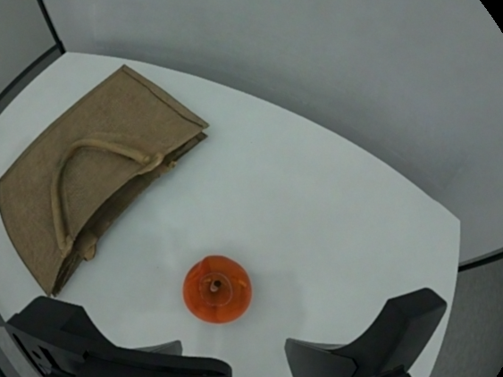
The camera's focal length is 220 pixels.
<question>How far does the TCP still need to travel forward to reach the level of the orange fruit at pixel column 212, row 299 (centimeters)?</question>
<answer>6.3</answer>
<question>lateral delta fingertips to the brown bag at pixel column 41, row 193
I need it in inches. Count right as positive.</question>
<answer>-12.5</answer>
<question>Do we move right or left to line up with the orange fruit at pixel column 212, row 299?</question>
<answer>left</answer>
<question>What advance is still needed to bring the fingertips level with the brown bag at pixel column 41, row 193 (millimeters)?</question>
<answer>170</answer>
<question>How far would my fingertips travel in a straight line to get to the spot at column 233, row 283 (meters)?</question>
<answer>0.089</answer>
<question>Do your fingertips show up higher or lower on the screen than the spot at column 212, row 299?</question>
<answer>lower</answer>
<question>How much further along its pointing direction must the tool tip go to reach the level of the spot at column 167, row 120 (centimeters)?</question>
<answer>25.1</answer>
